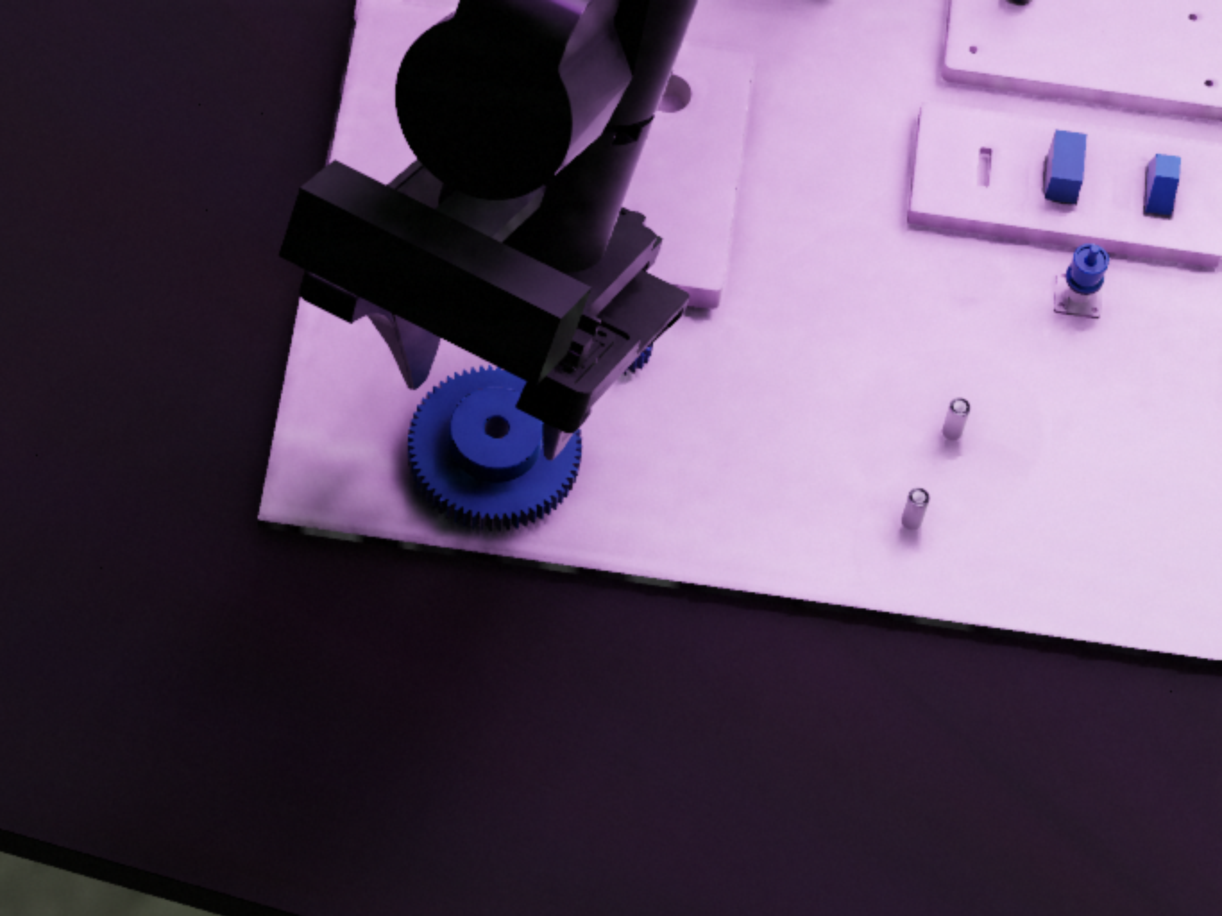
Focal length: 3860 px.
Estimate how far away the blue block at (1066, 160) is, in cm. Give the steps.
True span ≈ 2.6 cm
Edges: (1062, 202), (1069, 130)
Span in the image = sqrt((1069 - 1062)^2 + (202 - 130)^2) = 72 px
Distance = focal length * true span / span in the image = 3860 * 2.6 / 72 = 139.4 cm
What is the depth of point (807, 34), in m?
1.475
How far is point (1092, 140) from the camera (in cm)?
144.9
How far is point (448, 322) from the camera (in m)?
1.170
